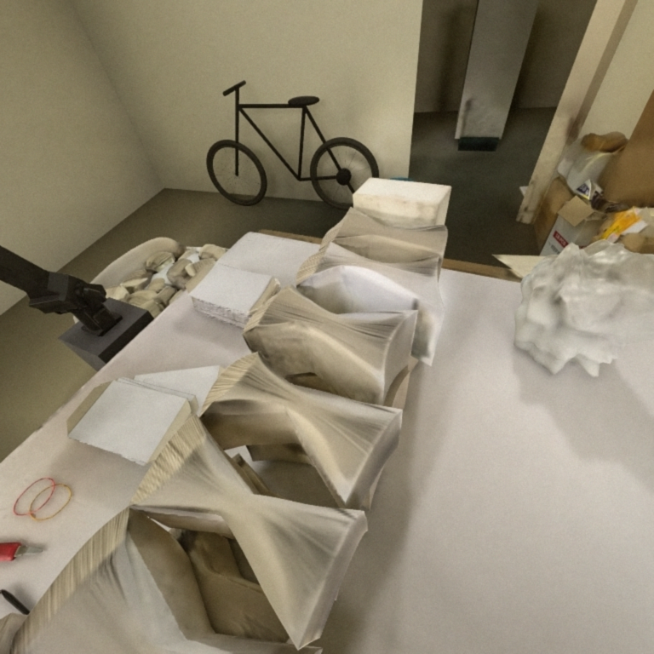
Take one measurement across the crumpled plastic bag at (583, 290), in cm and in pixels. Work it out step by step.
Actual span ≈ 18.3 cm
Opposite edges: (583, 248), (583, 369)
Span in pixels = 369 - 248 = 121 px
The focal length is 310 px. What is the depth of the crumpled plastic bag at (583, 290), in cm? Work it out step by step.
Depth = focal length × actual span / span in pixels = 310 × 18.3 / 121 = 46.9 cm
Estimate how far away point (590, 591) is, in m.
0.334
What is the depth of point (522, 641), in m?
0.315
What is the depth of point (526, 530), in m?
0.375
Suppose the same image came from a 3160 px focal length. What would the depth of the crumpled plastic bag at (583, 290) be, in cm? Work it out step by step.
Depth = focal length × actual span / span in pixels = 3160 × 18.3 / 121 = 477.9 cm
